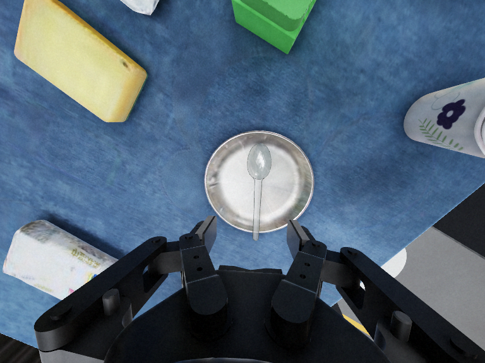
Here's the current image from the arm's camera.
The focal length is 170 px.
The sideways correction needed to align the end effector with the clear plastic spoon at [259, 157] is 8 mm right.
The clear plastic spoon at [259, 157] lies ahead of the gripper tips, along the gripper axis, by 76 mm.
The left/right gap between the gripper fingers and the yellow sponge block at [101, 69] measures 151 mm left.
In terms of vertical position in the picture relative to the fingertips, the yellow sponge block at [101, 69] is further up.
